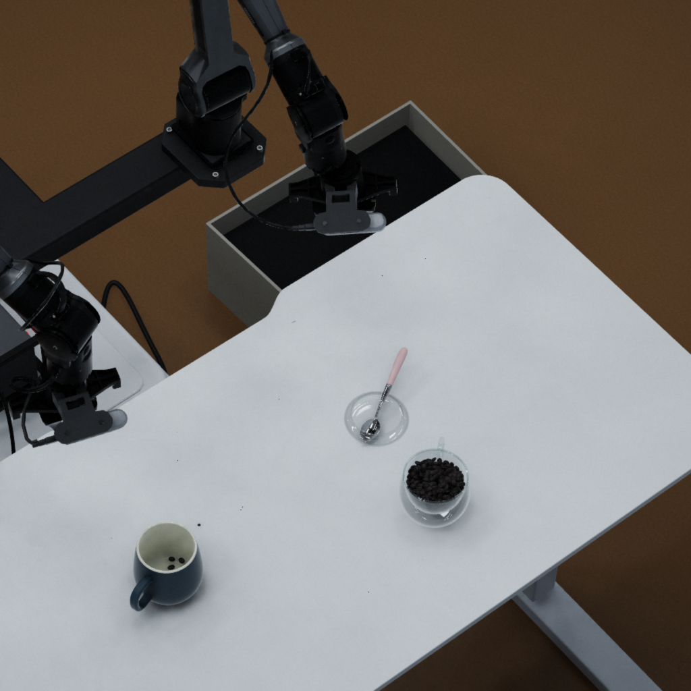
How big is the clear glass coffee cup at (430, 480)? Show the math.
True span: about 10.6 cm
Opposite edges: (413, 455), (456, 520)
Span in the image = sqrt((456 - 413)^2 + (520 - 455)^2) = 78 px
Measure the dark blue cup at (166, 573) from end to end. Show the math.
True span: about 11.1 cm
Opposite edges: (164, 604), (172, 521)
Span in the image = sqrt((172 - 164)^2 + (604 - 521)^2) = 83 px
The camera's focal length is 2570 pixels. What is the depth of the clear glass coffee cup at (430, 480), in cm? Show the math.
Distance = focal length * true span / span in the image = 2570 * 10.6 / 78 = 349.3 cm
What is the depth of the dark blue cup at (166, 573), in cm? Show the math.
Distance = focal length * true span / span in the image = 2570 * 11.1 / 83 = 343.7 cm
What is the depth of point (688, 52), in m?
5.086
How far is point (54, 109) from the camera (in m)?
4.961
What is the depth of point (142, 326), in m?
4.643
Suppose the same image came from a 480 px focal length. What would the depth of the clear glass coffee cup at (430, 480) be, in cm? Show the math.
Distance = focal length * true span / span in the image = 480 * 10.6 / 78 = 65.2 cm
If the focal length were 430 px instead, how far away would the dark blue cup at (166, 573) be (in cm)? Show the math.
Distance = focal length * true span / span in the image = 430 * 11.1 / 83 = 57.5 cm
